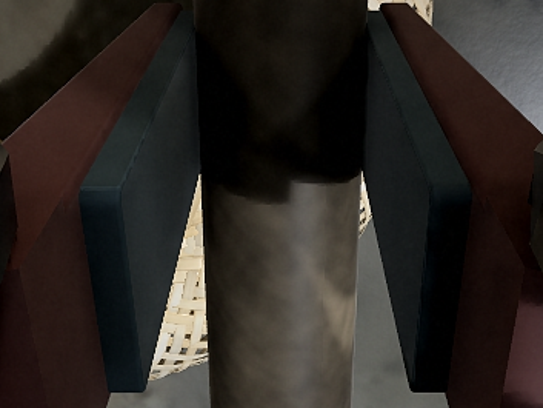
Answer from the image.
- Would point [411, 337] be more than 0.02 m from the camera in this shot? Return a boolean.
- True
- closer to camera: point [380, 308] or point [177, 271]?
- Point [177, 271]
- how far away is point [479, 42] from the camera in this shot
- 0.493 m
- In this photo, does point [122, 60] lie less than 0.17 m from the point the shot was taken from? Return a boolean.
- True
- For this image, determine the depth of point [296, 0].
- 0.087 m
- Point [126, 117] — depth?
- 0.066 m
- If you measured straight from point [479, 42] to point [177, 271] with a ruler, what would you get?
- 0.273 m
